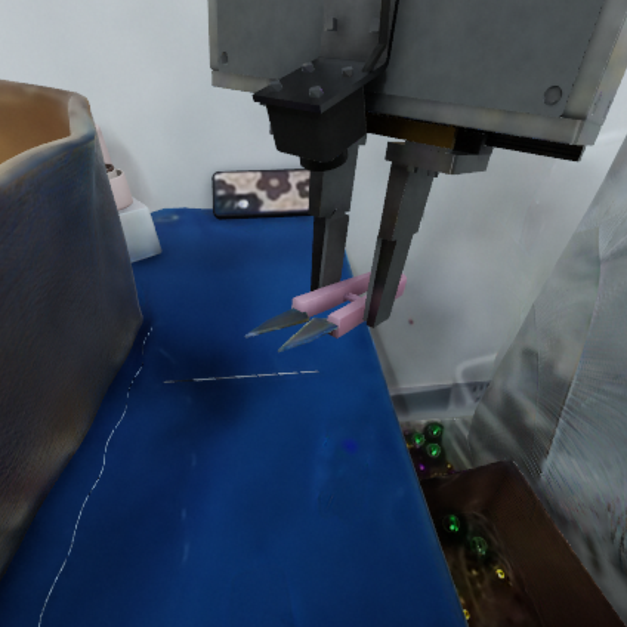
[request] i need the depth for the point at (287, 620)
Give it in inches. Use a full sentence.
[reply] Relative to the camera, the point at (287, 620) sits at a depth of 7.7 inches.
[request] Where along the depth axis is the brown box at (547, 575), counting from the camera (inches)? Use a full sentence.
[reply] Looking through the camera, the brown box at (547, 575) is about 21.4 inches away.
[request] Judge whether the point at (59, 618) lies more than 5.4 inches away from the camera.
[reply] Yep
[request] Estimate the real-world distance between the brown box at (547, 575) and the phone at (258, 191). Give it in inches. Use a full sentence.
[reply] The Euclidean distance from the brown box at (547, 575) to the phone at (258, 191) measures 28.9 inches.
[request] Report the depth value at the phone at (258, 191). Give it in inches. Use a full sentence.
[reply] The camera sees the phone at (258, 191) at a depth of 25.4 inches.
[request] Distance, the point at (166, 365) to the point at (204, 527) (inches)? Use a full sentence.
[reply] The point at (166, 365) and the point at (204, 527) are 6.5 inches apart.
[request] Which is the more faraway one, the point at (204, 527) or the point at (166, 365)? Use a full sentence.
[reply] Out of the point at (204, 527) and the point at (166, 365), the one further from the camera is the point at (166, 365).
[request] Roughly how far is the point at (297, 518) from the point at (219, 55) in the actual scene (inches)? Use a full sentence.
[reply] Taking depth into account, the point at (297, 518) and the point at (219, 55) are 9.7 inches apart.
